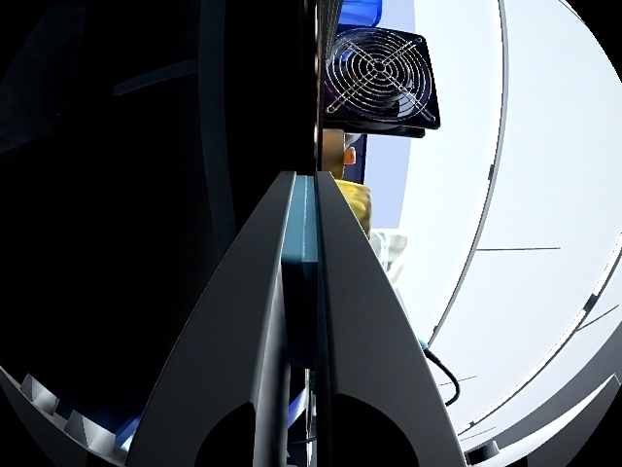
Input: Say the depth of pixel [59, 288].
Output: approx. 404 mm
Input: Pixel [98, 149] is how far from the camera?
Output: approx. 549 mm
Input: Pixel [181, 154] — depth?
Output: approx. 1127 mm
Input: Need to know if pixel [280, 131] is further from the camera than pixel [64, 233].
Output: nope
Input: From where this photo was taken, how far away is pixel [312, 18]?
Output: approx. 53 mm
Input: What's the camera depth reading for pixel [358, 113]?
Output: approx. 260 mm
